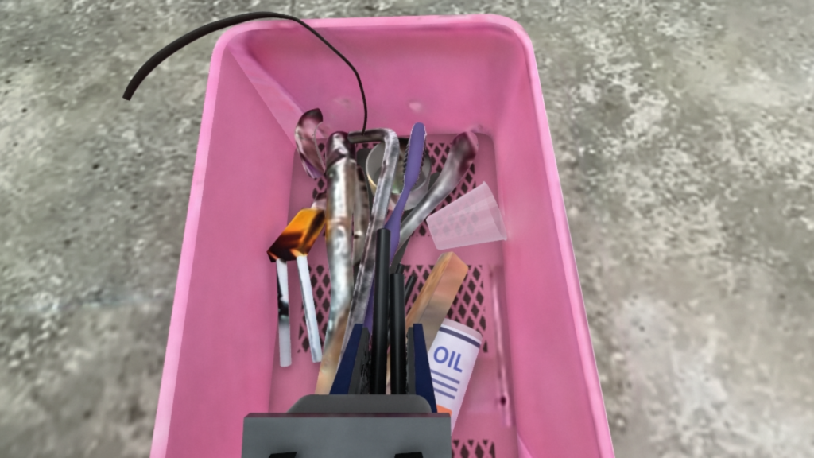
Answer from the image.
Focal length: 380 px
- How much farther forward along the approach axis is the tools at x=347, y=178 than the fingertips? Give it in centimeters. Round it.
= 17
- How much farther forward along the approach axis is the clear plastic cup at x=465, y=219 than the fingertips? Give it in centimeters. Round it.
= 14
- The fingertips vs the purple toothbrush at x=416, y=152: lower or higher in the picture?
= lower
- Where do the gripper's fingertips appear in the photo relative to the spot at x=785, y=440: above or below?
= above
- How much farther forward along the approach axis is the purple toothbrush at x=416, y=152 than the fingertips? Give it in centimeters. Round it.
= 16
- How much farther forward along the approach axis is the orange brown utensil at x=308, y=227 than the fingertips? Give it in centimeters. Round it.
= 15
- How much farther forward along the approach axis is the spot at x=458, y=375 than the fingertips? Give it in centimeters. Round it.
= 8
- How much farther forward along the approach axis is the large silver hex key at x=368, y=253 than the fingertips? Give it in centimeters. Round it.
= 13
